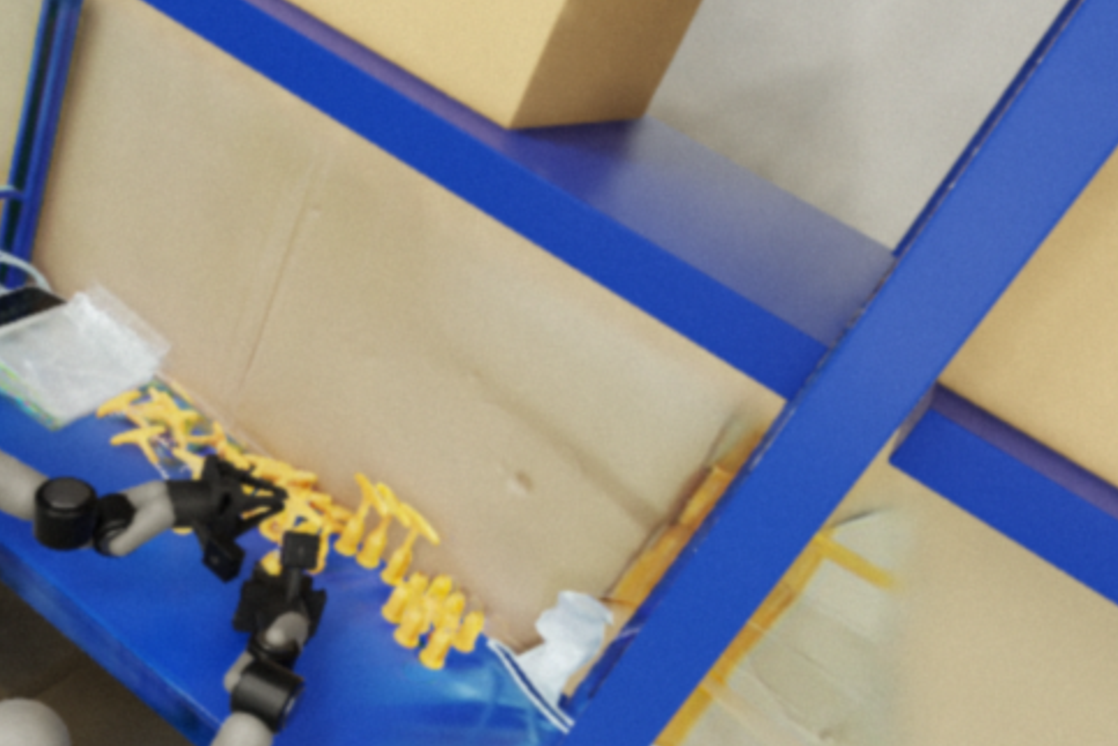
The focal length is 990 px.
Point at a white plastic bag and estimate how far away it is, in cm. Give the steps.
Pixel: (563, 654)
Edges: (537, 622), (589, 662)
Span in the image = √((589 - 537)² + (662 - 622)²) = 66 px
Physical span ≈ 8.6 cm
Depth = focal length × physical span / span in the image = 990 × 8.6 / 66 = 129.0 cm
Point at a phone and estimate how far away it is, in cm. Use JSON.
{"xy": [24, 309], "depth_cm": 151.9}
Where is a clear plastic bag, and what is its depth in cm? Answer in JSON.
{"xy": [107, 364], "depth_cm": 150.3}
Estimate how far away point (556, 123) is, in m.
0.853
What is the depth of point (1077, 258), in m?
0.615
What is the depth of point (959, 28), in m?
1.230
